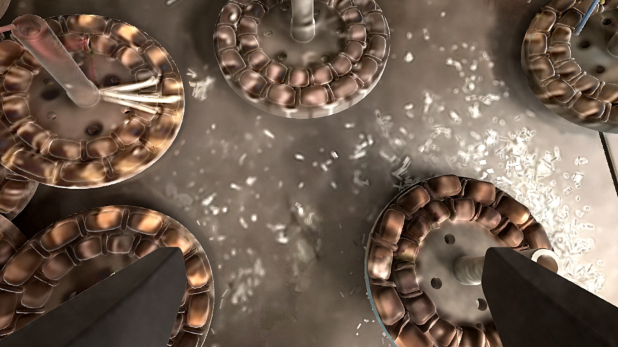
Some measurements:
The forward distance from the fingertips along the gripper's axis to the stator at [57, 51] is 13.9 centimeters.
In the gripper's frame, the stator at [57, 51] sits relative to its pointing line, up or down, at 3.4 centimeters up.
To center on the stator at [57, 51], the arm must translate left.
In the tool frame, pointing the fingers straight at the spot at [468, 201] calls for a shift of 10.1 centimeters to the right and 7.5 centimeters down.
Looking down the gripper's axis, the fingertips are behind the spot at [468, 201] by 16.7 centimeters.
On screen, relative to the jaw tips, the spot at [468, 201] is higher.
